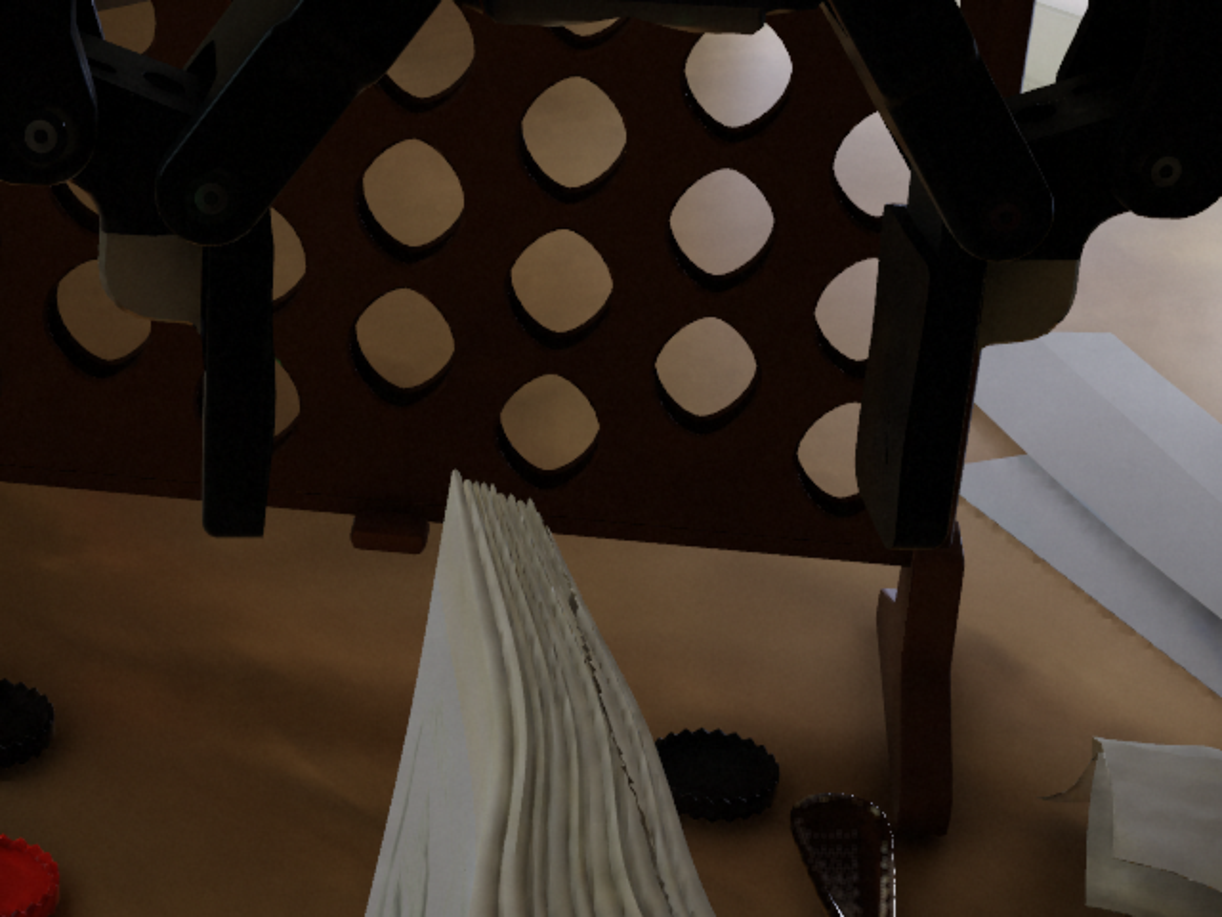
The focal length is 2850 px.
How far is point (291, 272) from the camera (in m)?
0.920
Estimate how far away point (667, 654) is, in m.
0.719
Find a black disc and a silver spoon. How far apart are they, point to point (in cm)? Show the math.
Black disc: at (730, 763), depth ≈ 66.6 cm
Silver spoon: at (858, 830), depth ≈ 65.0 cm
Difference across the image ≈ 3.2 cm
Depth difference = 66.6 − 65.0 = 1.6 cm
Straight-line distance = √(difference across the image² + depth difference²) = √(3.2² + 1.6²) = 3.6 cm
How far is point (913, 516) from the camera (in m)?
0.340
